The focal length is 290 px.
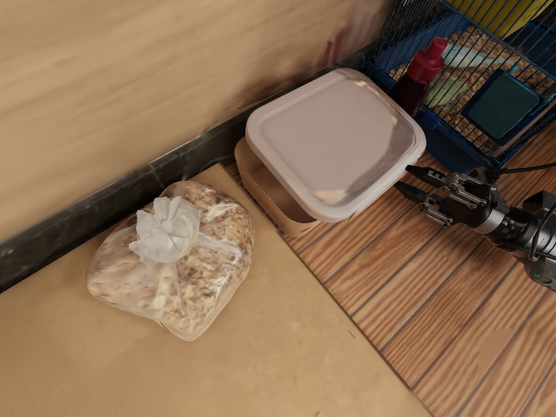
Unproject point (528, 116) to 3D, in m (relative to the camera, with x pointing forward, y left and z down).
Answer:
(0.454, -0.391, -0.143)

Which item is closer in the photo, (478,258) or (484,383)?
(484,383)

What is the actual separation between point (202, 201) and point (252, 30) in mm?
248

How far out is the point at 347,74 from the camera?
0.50 m

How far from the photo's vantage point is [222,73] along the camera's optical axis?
1.403 ft

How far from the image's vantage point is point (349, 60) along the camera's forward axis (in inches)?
24.12

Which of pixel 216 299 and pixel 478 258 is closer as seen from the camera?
pixel 216 299

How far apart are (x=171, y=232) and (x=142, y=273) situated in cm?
7.1

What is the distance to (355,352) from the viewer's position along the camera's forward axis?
17.16 inches

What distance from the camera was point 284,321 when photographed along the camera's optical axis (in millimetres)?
445

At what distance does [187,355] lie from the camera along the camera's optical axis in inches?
16.36

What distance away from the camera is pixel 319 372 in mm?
421

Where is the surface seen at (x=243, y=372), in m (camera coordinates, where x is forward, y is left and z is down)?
(0.413, 0.049, 0.232)

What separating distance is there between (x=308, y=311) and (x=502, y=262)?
0.41 m

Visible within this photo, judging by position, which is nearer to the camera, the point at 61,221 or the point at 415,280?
the point at 61,221

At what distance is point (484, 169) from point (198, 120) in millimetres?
466

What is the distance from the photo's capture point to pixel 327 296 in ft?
1.53
